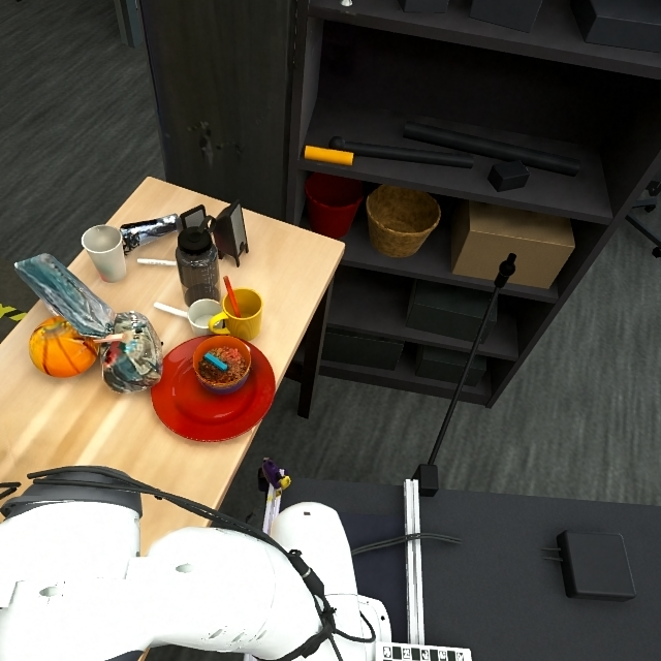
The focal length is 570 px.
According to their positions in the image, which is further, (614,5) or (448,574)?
(614,5)

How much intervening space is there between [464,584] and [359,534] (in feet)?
0.72

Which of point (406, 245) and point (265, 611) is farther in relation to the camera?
point (406, 245)

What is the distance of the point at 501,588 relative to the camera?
1104 mm

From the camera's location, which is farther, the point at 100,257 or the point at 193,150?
the point at 193,150

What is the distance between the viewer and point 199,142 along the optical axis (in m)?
1.56

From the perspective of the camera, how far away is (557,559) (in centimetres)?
112.9

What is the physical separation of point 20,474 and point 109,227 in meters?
0.57

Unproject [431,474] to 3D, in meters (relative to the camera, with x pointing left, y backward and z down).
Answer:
(-0.208, -1.177, 0.297)

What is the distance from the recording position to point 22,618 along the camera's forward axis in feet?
1.48

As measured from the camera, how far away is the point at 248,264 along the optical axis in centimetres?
146.2

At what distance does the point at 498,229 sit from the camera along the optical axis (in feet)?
5.57

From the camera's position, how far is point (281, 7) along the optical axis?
1.23m

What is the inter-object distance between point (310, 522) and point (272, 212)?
1.15m

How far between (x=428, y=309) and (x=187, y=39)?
1150mm

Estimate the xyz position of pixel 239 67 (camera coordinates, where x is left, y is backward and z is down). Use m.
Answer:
(0.218, -1.362, -0.628)

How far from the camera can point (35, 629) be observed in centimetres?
44.4

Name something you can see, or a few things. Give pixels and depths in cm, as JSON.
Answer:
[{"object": "orange toy basketball", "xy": [70, 347], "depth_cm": 116.2}, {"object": "plastic bag", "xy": [133, 347], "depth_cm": 115.9}, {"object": "yellow mug", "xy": [249, 297], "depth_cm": 130.9}, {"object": "white cup", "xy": [98, 239], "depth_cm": 134.7}, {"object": "orange bowl", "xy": [242, 348], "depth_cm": 124.8}]
